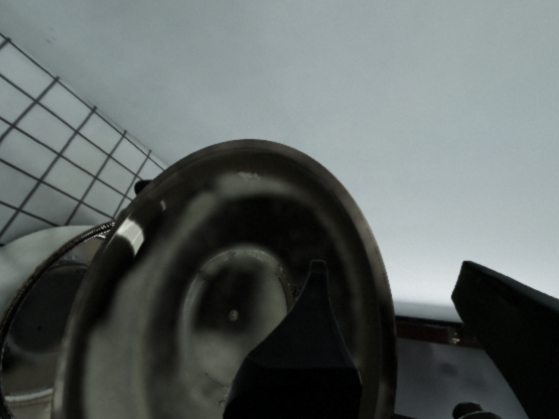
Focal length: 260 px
| fingertip distance (the spot at pixel <188, 19>) | 277 millimetres |
| the spot at pixel <210, 135> L/R of the fingertips | Left |
| fingertips to the spot at pixel <341, 62> along approach axis | 188 millimetres |
